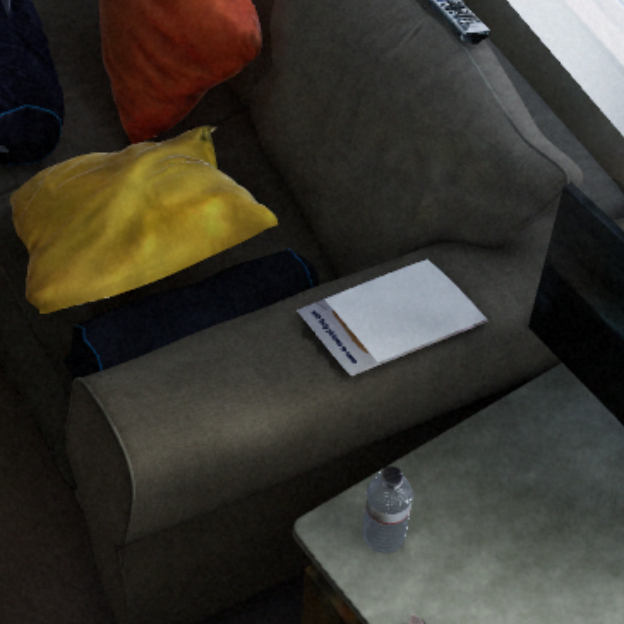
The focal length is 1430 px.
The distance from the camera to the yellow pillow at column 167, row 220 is 226 cm.
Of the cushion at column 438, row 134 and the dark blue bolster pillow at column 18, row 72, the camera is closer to the cushion.
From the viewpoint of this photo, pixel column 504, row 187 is 211 cm away.
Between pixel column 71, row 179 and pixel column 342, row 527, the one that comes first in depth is pixel column 342, row 527.
